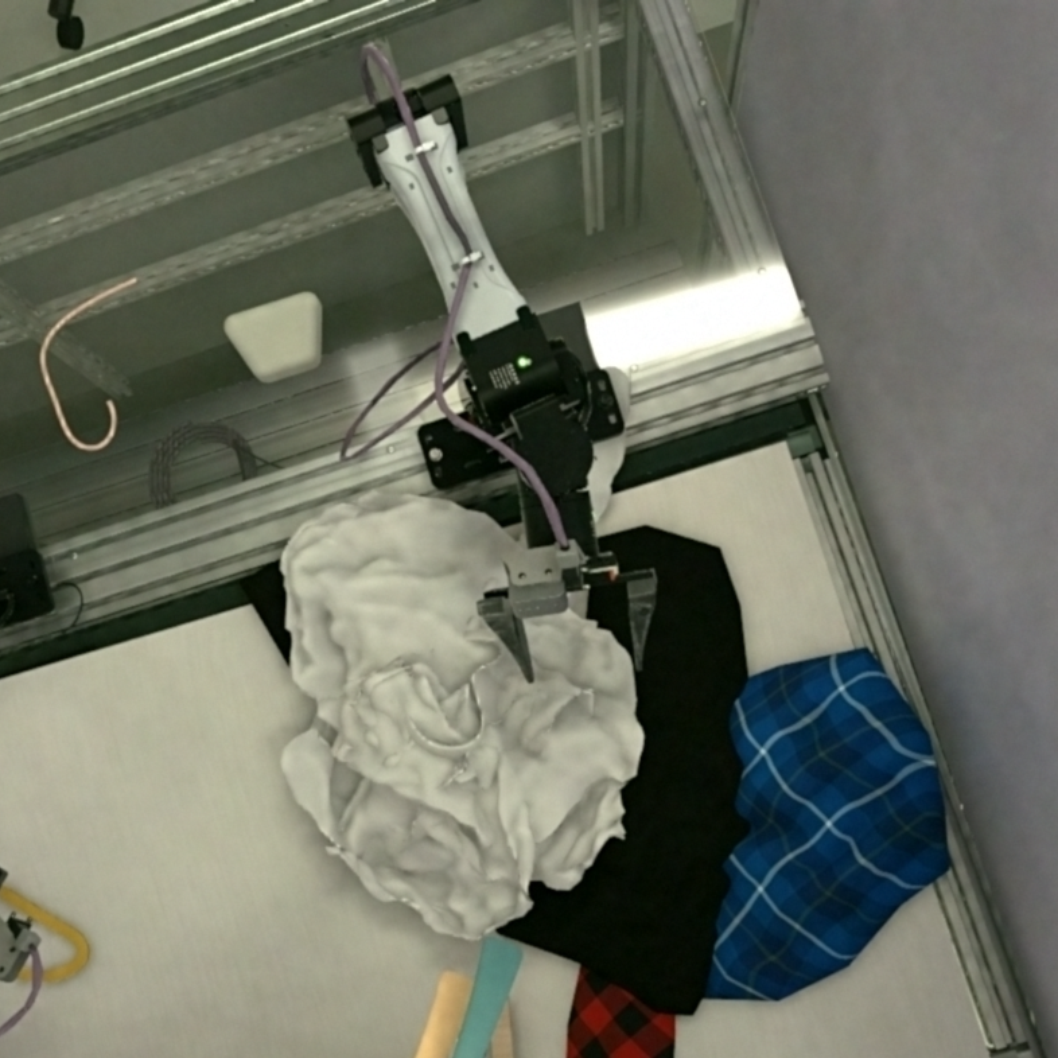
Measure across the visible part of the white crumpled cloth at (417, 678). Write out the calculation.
Actual size: about 42.7 cm
Opposite edges: (297, 528), (579, 880)
Apparent size = sqrt((579 - 297)^2 + (880 - 528)^2) = 451 px
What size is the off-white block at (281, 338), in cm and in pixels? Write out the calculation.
Actual size: about 8.7 cm
Opposite edges: (239, 352), (321, 326)
Apparent size = sqrt((321 - 239)^2 + (352 - 326)^2) = 86 px
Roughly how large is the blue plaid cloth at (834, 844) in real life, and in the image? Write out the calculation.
Actual size: about 31.4 cm
Opposite edges: (822, 979), (853, 649)
Apparent size = sqrt((853 - 822)^2 + (979 - 649)^2) = 331 px
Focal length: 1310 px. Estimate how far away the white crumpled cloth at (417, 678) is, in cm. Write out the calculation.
Distance = focal length * actual size / apparent size = 1310 * 42.7 / 451 = 124.0 cm
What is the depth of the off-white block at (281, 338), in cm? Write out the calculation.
Distance = focal length * actual size / apparent size = 1310 * 8.7 / 86 = 132.5 cm
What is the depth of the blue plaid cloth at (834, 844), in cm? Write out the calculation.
Distance = focal length * actual size / apparent size = 1310 * 31.4 / 331 = 124.3 cm
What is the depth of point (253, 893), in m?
1.32
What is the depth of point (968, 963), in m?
1.25
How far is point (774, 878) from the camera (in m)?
1.21
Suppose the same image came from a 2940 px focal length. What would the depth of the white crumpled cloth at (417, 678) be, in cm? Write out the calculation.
Distance = focal length * actual size / apparent size = 2940 * 42.7 / 451 = 278.4 cm
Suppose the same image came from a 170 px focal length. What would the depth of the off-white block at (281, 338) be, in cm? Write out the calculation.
Distance = focal length * actual size / apparent size = 170 * 8.7 / 86 = 17.2 cm
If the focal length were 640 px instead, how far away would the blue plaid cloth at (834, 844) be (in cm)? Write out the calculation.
Distance = focal length * actual size / apparent size = 640 * 31.4 / 331 = 60.7 cm
